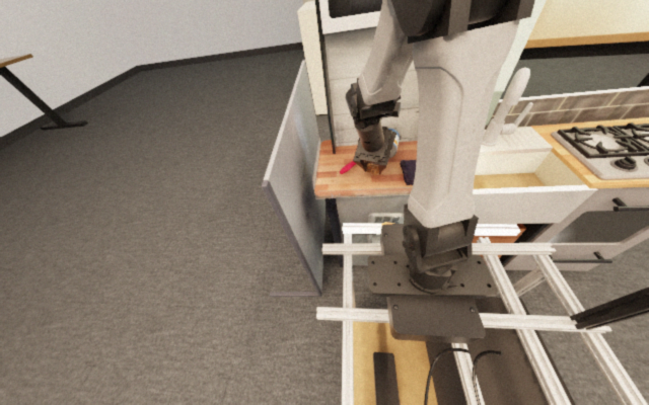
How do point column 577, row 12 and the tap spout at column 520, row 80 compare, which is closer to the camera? the tap spout at column 520, row 80
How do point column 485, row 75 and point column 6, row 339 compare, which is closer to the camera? point column 485, row 75
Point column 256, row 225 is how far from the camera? 127.2 cm
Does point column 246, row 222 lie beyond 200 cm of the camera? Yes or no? no
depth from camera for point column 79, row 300 109.7 cm
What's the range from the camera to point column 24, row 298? 114.7 cm
